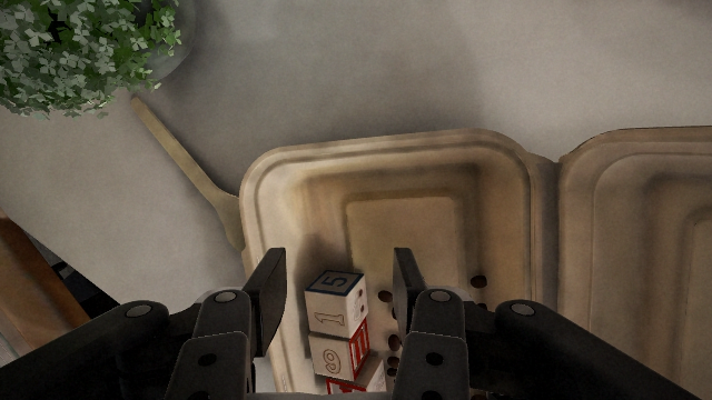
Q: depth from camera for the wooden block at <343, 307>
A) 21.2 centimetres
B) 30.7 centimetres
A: A
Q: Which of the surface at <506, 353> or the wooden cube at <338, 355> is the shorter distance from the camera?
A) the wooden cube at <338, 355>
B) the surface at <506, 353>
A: B
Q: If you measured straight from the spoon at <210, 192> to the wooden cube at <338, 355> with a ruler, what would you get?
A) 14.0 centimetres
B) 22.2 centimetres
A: A
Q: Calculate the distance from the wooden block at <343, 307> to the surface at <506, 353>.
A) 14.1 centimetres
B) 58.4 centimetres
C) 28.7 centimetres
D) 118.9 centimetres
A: A
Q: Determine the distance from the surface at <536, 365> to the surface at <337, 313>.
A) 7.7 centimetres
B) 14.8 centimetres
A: B
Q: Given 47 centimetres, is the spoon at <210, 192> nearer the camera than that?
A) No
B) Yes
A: B
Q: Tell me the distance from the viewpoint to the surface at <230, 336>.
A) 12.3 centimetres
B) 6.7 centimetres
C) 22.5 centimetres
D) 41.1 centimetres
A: B
